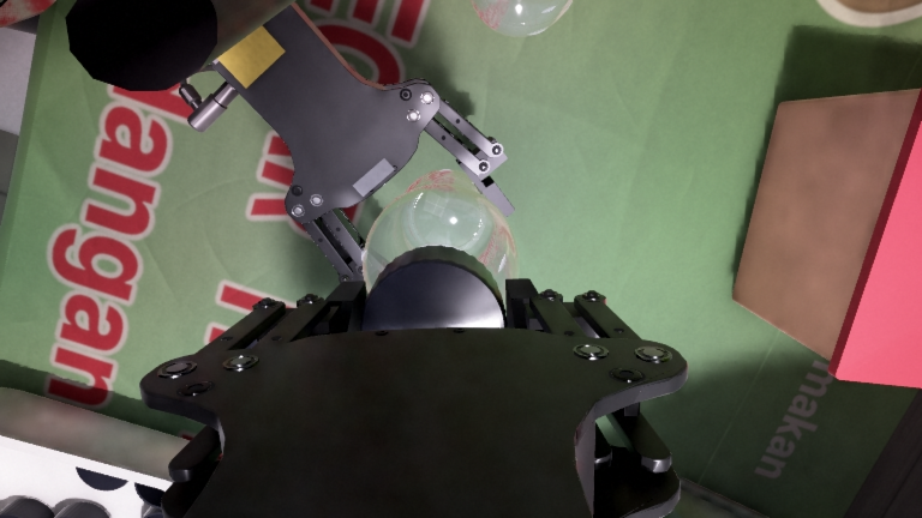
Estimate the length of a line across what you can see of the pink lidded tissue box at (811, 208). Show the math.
True span: about 13.5 cm
Endpoints: (773, 325), (850, 94)
Apparent span = sqrt((850 - 773)^2 + (325 - 94)^2) = 243 px
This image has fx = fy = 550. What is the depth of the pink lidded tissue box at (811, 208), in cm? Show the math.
Distance from the camera = focal length * true span / apparent span = 550 * 13.5 / 243 = 30.6 cm
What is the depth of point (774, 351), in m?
0.395
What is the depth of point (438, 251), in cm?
15.4
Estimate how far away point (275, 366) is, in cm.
9.3
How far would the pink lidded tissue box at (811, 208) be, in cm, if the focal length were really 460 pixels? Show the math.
Distance from the camera = focal length * true span / apparent span = 460 * 13.5 / 243 = 25.6 cm
